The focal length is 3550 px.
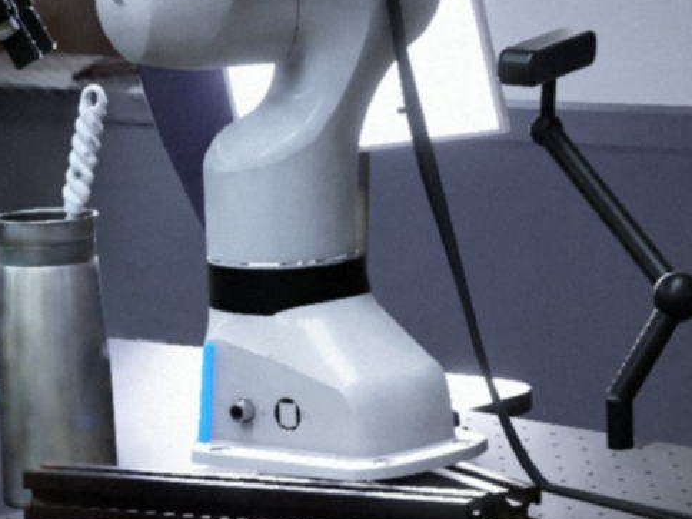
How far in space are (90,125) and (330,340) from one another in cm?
36.6

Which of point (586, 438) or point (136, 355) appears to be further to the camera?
point (136, 355)

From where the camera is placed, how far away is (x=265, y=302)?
252.5 centimetres

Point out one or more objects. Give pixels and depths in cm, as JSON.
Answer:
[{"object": "silver metal jug", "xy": [52, 352], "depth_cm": 279.5}, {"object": "bottle brush", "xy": [76, 203], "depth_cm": 278.9}]

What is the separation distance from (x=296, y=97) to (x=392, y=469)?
0.279 meters

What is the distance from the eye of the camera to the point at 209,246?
2.563 meters

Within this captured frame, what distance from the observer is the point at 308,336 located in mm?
2511

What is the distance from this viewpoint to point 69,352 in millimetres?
2798

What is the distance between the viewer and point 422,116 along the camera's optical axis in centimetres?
251.5

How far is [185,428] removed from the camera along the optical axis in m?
3.130

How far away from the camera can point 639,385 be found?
9.075 feet

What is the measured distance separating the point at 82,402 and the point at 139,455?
0.735 ft

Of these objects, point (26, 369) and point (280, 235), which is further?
point (26, 369)

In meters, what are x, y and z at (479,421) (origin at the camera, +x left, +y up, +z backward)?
(-0.109, -0.132, -2.897)

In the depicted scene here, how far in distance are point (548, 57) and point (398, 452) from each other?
47.6 centimetres

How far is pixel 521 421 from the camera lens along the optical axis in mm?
2891

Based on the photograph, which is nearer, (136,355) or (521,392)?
(521,392)

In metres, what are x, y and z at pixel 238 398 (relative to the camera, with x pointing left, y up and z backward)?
(0.077, -0.099, -2.539)
